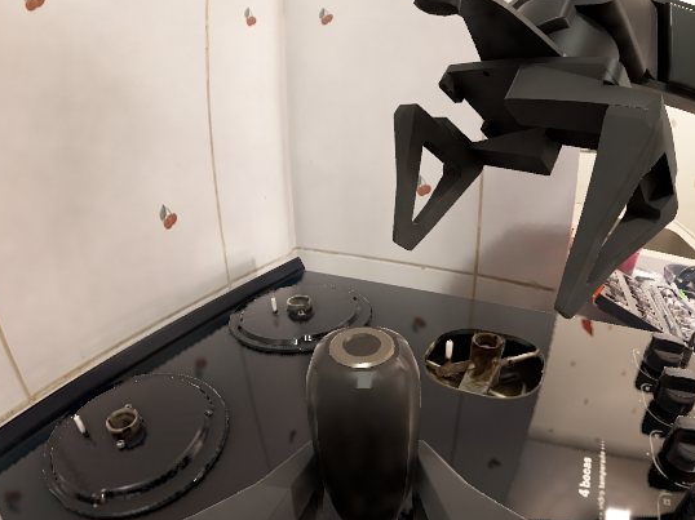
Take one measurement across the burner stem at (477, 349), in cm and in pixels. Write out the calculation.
Physical size ≈ 4.4 cm
Edges: (472, 379), (481, 332)
Size in pixels = √((481 - 472)² + (379 - 332)²) = 48 px
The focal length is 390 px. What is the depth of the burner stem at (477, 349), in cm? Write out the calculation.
Depth = focal length · physical size / size in pixels = 390 · 4.4 / 48 = 35.8 cm
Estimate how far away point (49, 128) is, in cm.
26.2
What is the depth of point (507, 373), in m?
0.437
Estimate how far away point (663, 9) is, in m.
0.157
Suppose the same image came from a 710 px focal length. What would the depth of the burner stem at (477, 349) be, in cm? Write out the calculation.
Depth = focal length · physical size / size in pixels = 710 · 4.4 / 48 = 65.1 cm
